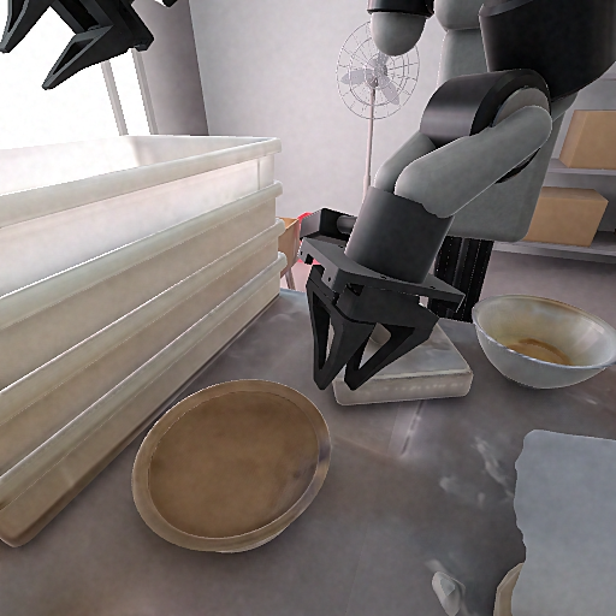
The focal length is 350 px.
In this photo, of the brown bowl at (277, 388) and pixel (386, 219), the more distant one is the brown bowl at (277, 388).
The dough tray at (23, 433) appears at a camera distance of 24.9 centimetres.
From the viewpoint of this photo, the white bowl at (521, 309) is 45.4 centimetres away.
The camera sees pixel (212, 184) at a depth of 38.1 centimetres.
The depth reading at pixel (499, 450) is 33.6 centimetres.
